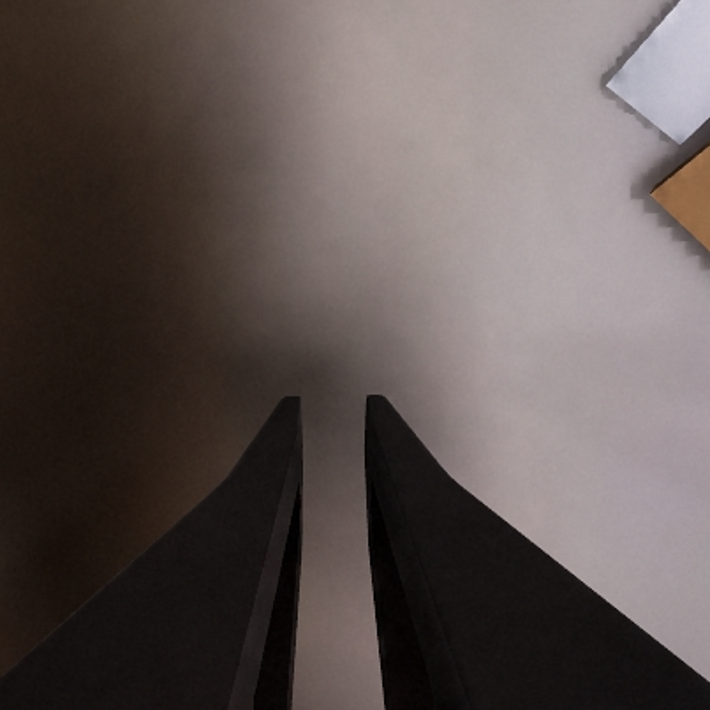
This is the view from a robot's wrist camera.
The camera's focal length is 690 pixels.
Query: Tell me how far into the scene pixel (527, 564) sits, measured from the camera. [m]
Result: 0.066 m
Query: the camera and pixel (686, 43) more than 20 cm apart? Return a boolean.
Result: false
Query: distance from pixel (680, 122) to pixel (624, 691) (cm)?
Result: 7.5 cm
